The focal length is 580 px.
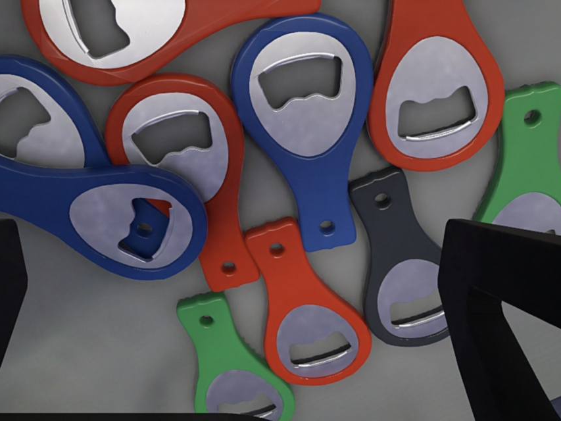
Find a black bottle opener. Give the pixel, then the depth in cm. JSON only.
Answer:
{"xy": [406, 254], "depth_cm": 24.0}

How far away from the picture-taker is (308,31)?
18.9cm

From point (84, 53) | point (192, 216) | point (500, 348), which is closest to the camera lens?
point (500, 348)

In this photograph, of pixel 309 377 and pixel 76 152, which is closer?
pixel 76 152

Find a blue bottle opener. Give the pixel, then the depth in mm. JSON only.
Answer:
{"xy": [12, 186], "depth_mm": 202}

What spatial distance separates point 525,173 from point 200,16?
0.135 meters

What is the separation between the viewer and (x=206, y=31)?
0.186 m

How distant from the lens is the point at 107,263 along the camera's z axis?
0.728 feet

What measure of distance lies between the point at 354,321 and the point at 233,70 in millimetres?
125

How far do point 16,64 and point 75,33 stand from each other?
0.023 meters

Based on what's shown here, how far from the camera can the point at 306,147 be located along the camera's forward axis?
0.694 ft

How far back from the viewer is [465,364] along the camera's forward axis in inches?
3.75

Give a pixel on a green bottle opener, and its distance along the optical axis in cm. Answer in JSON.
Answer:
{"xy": [240, 368], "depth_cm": 26.6}

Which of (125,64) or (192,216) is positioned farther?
(192,216)

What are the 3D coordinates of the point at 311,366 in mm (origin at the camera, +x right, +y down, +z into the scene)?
(14, 73, 270)

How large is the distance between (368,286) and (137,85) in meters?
0.126

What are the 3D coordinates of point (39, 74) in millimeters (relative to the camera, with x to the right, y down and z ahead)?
(-80, -45, 189)

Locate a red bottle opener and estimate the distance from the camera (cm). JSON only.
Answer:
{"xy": [212, 170], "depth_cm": 21.3}

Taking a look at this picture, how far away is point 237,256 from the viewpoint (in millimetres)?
233

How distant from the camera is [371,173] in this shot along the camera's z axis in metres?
0.223

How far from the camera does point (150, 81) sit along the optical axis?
0.634 feet
